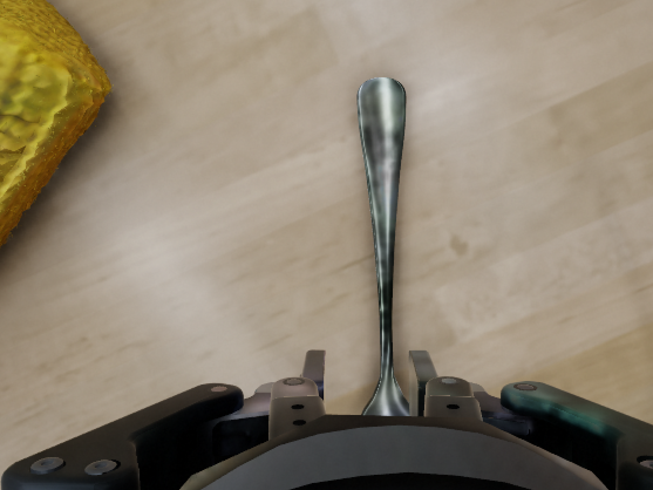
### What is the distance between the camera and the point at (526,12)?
244 millimetres

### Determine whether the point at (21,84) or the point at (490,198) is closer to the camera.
The point at (21,84)

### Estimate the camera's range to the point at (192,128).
257 millimetres

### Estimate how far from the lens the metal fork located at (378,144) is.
249 millimetres

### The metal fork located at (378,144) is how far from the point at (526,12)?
82 millimetres

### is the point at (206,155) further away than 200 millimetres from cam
Yes

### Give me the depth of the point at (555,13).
243 millimetres

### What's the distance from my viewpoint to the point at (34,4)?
242 millimetres

